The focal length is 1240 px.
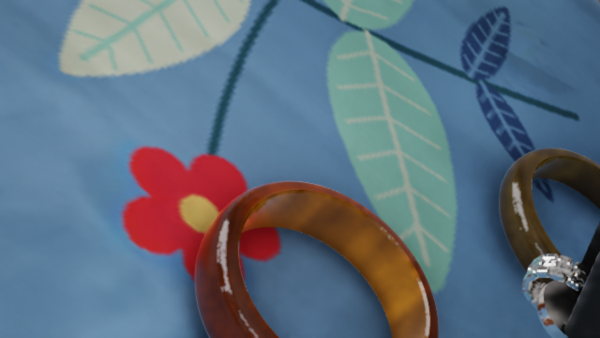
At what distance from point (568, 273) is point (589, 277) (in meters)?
0.02

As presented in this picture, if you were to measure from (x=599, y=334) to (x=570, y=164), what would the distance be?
13.1cm

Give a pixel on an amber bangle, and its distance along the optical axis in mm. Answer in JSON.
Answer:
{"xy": [234, 317], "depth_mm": 319}

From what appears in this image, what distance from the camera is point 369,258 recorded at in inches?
14.62

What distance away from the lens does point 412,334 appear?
35.6 centimetres

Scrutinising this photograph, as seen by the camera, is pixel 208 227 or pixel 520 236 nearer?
pixel 208 227

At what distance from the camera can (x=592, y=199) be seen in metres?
0.47

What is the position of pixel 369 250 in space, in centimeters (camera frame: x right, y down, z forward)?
(2.1, 2.4, 37.0)

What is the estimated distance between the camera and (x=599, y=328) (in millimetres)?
334

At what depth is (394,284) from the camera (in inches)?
14.46

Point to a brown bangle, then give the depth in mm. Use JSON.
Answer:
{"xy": [579, 179], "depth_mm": 463}

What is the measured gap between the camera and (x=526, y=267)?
417mm

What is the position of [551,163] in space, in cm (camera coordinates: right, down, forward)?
(9.2, -0.2, 45.1)

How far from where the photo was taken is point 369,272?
1.225 feet

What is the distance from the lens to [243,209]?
340 mm

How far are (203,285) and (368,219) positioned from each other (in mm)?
61

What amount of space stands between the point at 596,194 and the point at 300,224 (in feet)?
0.48

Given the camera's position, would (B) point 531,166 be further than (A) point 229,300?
Yes

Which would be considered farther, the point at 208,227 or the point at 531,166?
the point at 531,166
